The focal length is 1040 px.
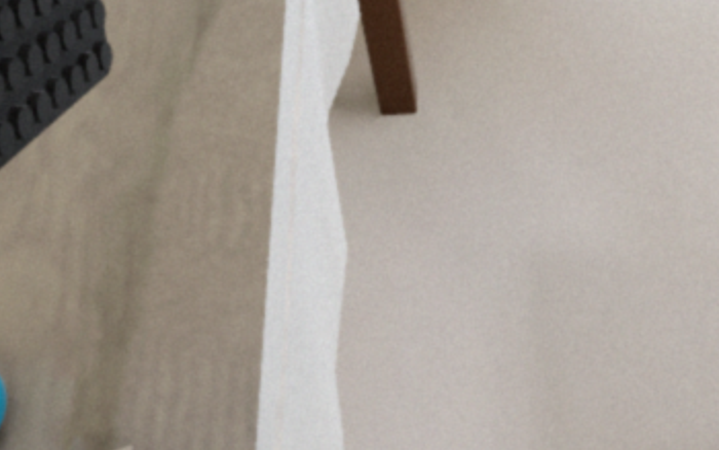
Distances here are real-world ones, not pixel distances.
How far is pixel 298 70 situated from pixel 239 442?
15.5cm

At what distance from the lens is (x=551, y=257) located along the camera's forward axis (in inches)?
44.95

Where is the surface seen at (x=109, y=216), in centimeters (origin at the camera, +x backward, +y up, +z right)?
(-32.7, 0.3, -7.3)

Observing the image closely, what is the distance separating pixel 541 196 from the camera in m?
1.187

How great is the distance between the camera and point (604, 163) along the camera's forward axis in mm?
1198

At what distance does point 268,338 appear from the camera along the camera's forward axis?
1.002ft

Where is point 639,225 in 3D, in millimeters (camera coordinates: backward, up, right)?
(-1147, -2, 313)

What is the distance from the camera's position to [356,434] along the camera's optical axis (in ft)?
3.512

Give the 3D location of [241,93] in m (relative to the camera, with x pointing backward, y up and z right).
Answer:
(-0.347, 0.043, -0.038)

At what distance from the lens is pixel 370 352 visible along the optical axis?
3.661 feet

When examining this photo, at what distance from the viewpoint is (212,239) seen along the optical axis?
12.49 inches

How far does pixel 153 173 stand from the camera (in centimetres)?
33.4

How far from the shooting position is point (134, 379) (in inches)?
11.67
